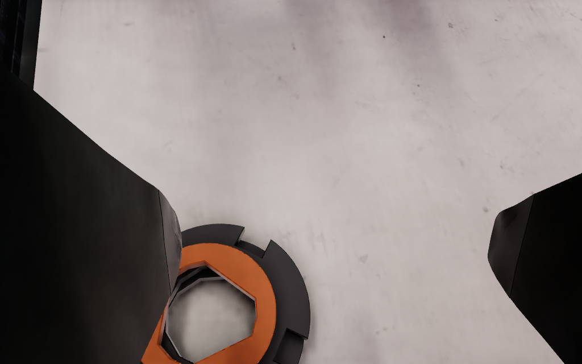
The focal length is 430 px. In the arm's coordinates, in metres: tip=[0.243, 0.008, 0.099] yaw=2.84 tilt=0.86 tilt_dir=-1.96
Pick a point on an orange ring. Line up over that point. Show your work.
Orange ring: at (236, 268)
Spot straight below the gripper: (299, 273)
Offset right in the picture ≈ -0.023 m
Offset up in the picture ≈ 0.000 m
Picture right, in the arm's axes = (cos(yaw), sin(yaw)) = (cos(2.84), sin(2.84)) = (-0.955, 0.297)
Picture up, in the arm's axes = (-sin(yaw), cos(yaw)) = (-0.297, -0.955)
Move = offset right · picture right + offset up · picture up = -0.023 · (-0.955, 0.297) + 0.000 · (-0.297, -0.955) = (0.022, -0.007) m
Target = tip + move = (0.243, 0.008) + (0.022, -0.007) = (0.265, 0.001) m
Distance to move = √(0.022² + (-0.007)²) = 0.023 m
Lined up before the move (within 0.02 m)? 0.023 ≥ 0.02, so no
